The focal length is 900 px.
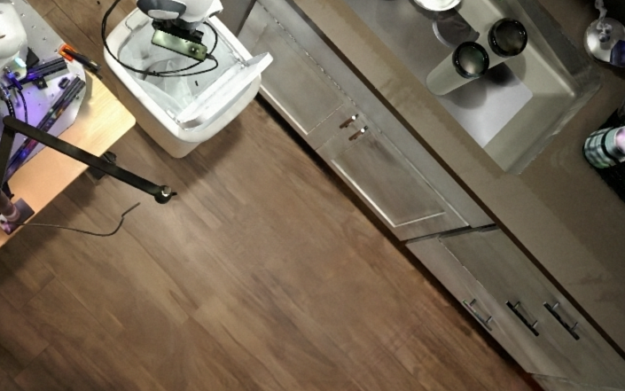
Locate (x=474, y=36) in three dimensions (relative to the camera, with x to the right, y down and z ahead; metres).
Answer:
(0.448, -0.438, 2.499)

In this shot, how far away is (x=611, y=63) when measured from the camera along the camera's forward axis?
7.499 ft

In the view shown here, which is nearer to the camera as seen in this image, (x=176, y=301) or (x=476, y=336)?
(x=176, y=301)

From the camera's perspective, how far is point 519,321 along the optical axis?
271.0 cm

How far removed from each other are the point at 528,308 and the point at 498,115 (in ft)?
1.815

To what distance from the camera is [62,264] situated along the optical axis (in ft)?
9.421

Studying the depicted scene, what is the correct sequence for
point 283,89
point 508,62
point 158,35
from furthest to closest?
point 283,89 → point 508,62 → point 158,35

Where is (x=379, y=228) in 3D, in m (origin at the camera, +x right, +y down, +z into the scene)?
(0.232, 0.113, 3.114)

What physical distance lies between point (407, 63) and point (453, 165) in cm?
37.4

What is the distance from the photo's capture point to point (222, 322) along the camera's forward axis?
2959 millimetres

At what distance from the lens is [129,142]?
296.5cm

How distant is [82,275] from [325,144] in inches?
34.72

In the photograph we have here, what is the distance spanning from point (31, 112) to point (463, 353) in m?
1.695

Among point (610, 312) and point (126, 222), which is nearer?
point (610, 312)

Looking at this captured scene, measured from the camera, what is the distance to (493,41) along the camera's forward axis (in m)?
2.243

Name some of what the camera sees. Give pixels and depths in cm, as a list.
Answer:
- cabinet door [371, 168]: 271.0 cm
- drawer [431, 253]: 286.0 cm
- translucent green cylinder [463, 71]: 221.6 cm

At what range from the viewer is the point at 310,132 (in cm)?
286.4

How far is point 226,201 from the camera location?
301.0 cm
